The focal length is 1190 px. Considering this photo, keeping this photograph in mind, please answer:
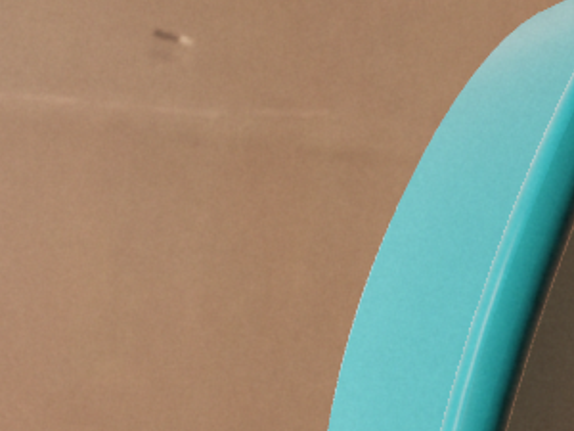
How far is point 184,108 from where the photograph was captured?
62.4 cm

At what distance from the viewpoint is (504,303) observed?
0.235 feet

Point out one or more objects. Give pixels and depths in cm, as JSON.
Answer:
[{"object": "teal tray", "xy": [561, 305], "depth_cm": 12.5}]

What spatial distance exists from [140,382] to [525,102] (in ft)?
1.99

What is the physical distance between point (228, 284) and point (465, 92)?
0.56 metres

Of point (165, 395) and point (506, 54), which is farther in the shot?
point (165, 395)

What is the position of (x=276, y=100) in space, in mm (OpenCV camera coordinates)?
(-5, -60, 623)

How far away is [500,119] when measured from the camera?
8.7 centimetres

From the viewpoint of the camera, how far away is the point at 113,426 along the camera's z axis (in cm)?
68.4

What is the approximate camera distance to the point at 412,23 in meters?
0.61

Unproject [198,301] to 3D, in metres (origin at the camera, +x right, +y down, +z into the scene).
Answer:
(-0.049, 0.048, 0.660)

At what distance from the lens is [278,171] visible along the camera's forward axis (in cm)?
63.6

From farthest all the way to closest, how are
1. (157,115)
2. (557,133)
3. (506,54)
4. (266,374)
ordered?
1. (266,374)
2. (157,115)
3. (506,54)
4. (557,133)

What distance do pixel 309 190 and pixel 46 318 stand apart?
161 millimetres

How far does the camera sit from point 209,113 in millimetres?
625

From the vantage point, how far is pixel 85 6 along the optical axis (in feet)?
1.99

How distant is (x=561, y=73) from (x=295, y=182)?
554 millimetres

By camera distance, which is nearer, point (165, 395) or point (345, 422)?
point (345, 422)
